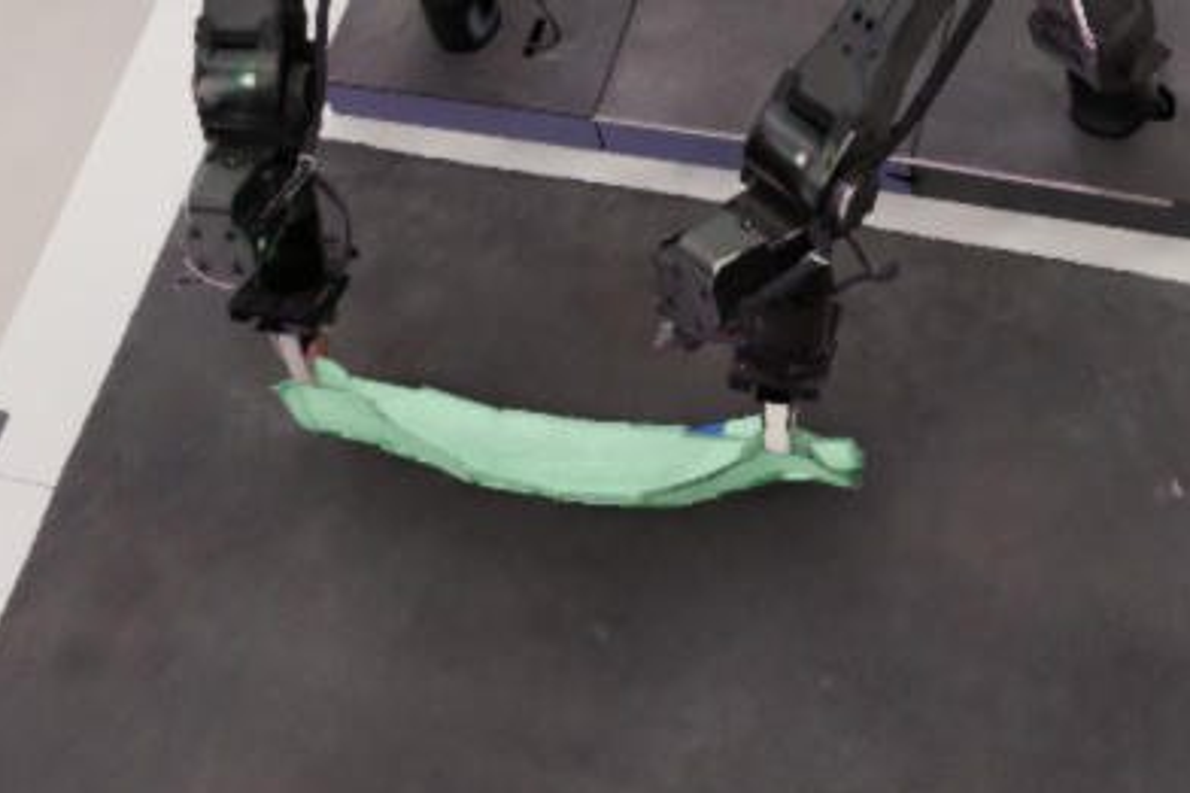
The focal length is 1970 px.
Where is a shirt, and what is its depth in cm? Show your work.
Pixel: (648, 475)
Opposite edges: (288, 408), (862, 486)
Size in pixels = √((862 - 288)² + (486 - 408)²) = 579 px
Real size ≈ 46.0 cm
Distance = focal length × real size / size in pixels = 1970 × 46.0 / 579 = 156.5 cm
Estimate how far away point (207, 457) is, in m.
1.684
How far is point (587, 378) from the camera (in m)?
1.635
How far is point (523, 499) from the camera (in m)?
1.604
